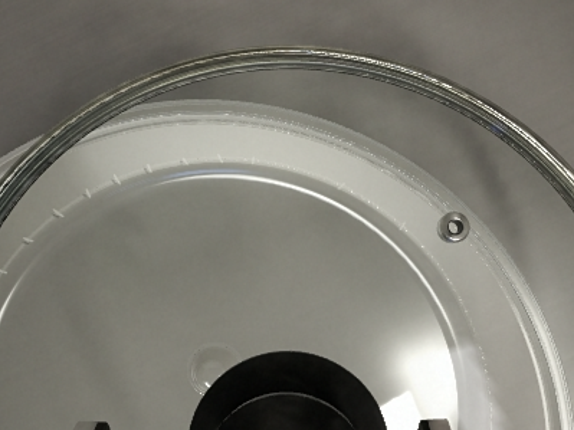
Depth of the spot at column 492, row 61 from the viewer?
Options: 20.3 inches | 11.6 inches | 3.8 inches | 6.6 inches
11.6 inches

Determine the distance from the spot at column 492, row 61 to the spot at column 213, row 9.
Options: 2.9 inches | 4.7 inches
4.7 inches

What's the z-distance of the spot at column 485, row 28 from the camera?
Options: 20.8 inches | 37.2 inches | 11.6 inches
11.6 inches

